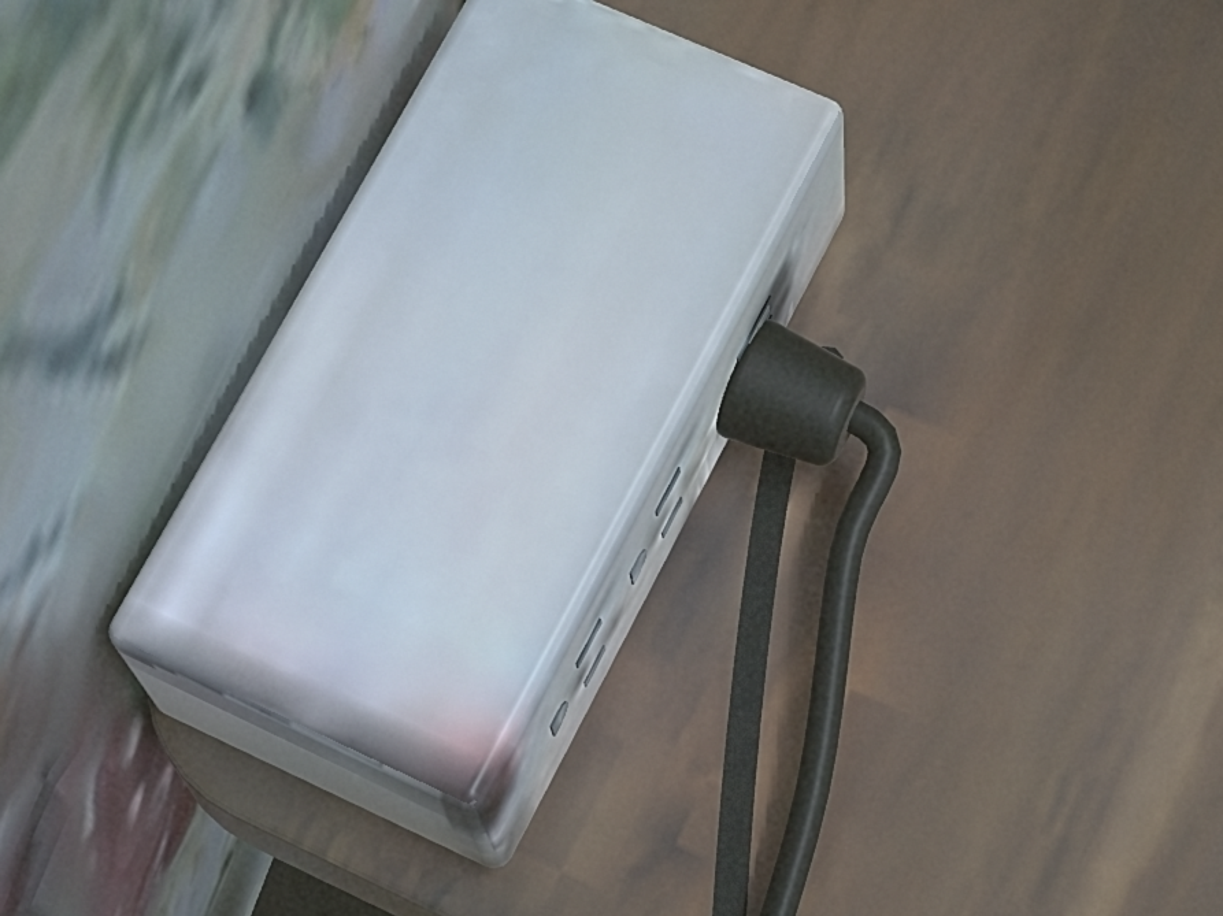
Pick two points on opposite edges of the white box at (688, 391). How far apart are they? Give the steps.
Real size ≈ 14.2 cm
Endpoints: (432, 840), (843, 121)
Size in the image = √((843 − 432)² + (840 − 121)²) = 828 px
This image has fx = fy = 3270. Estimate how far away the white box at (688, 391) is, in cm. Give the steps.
Depth = focal length × real size ÷ size in the image = 3270 × 14.2 ÷ 828 = 56.1 cm
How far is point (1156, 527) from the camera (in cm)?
58.5
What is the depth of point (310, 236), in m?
0.58
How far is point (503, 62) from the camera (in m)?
0.57
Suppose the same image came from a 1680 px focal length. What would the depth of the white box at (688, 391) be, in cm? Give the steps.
Depth = focal length × real size ÷ size in the image = 1680 × 14.2 ÷ 828 = 28.8 cm
